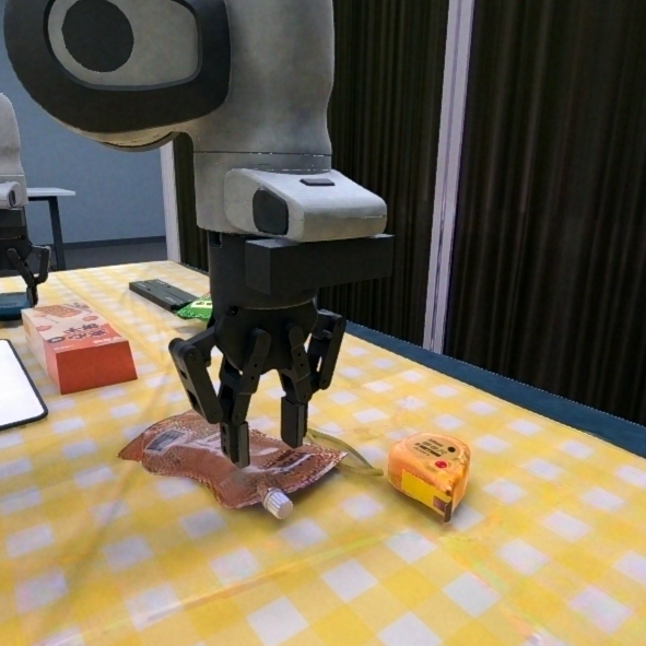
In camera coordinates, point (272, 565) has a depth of 35.1 cm.
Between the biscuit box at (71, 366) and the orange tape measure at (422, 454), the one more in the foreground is the orange tape measure.
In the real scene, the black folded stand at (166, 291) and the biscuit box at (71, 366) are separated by 42.9 cm, point to point.
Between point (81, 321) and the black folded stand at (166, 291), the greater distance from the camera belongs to the black folded stand at (166, 291).
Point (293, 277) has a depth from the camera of 27.6 cm.
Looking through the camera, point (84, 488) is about 42.7 cm away.
